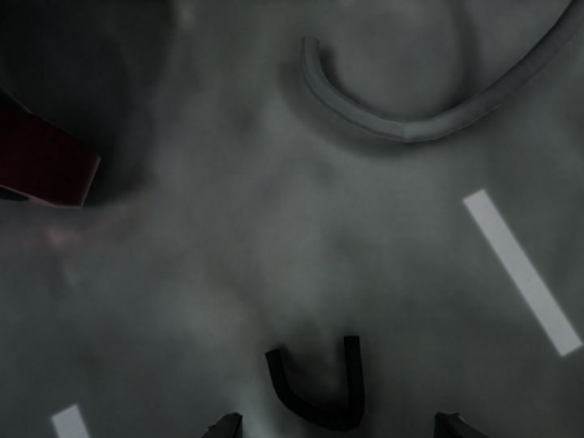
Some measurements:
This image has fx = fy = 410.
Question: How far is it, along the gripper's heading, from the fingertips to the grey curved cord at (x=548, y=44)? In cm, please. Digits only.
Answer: 4.2

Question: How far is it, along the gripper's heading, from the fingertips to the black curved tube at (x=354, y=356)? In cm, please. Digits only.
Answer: 2.7

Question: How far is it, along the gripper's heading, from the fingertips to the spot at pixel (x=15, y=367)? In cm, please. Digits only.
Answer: 3.1

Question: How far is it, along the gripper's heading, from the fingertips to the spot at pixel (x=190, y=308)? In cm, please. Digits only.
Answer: 3.9

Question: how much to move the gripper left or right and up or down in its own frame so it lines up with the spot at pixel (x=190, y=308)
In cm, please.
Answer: 4.3 to the left, 1.4 up

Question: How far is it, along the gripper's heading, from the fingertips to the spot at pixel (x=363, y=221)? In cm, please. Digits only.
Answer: 5.0

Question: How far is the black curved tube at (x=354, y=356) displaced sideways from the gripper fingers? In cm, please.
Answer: 0.7 to the right

